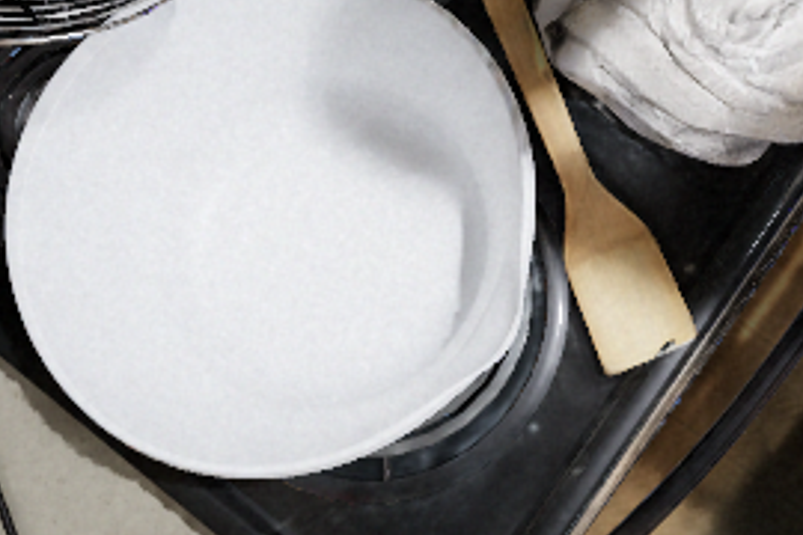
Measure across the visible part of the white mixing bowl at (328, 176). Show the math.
Physical size: about 28.0 cm
Edges: (38, 355), (508, 84)
Size in the image = sqrt((508 - 38)^2 + (355 - 84)^2) = 543 px
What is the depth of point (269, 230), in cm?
77.4
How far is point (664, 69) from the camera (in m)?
0.720
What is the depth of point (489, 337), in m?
0.642
